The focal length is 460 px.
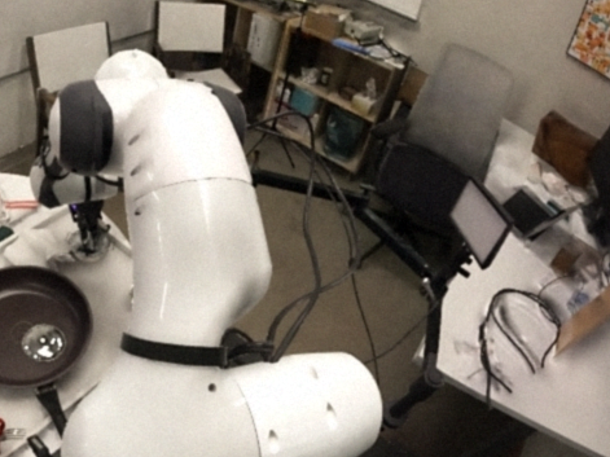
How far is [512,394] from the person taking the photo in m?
1.148

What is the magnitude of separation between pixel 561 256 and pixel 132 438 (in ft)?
5.507

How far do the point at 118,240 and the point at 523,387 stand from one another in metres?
1.178

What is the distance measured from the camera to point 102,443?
9.98 inches

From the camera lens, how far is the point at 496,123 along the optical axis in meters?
2.119

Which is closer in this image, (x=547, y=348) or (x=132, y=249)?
(x=132, y=249)

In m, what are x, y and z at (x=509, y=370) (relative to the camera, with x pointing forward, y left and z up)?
(1.204, -0.597, -0.407)

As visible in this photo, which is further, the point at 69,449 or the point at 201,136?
the point at 201,136

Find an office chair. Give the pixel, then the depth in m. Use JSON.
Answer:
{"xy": [460, 111], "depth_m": 2.180}

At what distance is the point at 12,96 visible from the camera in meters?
1.878

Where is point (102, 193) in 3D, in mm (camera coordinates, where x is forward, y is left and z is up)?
(776, 364, 59)

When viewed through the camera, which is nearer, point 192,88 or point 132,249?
point 132,249

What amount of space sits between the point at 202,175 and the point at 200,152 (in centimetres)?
2.0

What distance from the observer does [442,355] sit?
118.1 centimetres

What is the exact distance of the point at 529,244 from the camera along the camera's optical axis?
1.673m

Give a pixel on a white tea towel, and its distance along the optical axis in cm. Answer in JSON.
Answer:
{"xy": [33, 250], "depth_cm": 96.1}

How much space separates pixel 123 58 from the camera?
1.612 ft

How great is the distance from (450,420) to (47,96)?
2.264 m

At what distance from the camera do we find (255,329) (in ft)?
6.375
